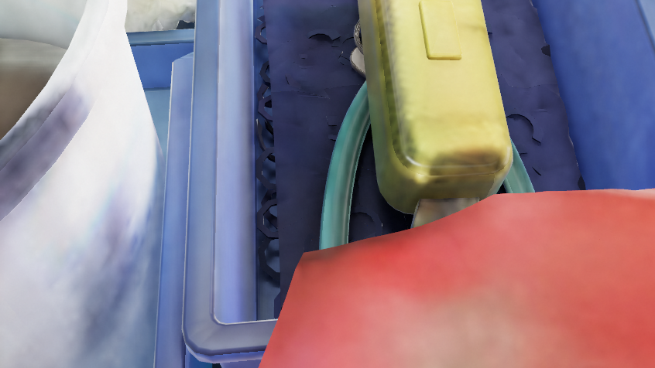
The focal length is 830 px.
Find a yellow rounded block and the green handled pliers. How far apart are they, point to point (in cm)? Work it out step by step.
Yellow rounded block: pixel (422, 70), depth ≈ 24.6 cm
Green handled pliers: pixel (329, 234), depth ≈ 24.3 cm
Offset in the image plane ≈ 5.6 cm
Depth offset = 24.6 - 24.3 = 0.3 cm
Distance = √(offset in the image plane² + depth offset²) = √(5.6² + 0.3²) = 5.6 cm
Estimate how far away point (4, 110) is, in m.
0.227
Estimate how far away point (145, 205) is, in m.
0.189
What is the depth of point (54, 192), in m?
0.149
